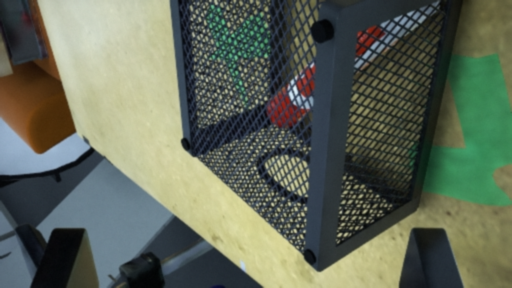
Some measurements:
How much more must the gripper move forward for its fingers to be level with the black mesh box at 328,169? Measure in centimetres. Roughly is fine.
5cm
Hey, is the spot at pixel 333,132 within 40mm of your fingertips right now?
No
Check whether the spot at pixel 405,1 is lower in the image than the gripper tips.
No
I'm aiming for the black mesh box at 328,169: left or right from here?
Right
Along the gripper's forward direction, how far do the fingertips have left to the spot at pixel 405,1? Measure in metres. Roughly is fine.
0.07m
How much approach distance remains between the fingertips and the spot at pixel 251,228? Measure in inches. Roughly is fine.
8in
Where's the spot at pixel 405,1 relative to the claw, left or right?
Right
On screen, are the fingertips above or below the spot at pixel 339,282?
Above
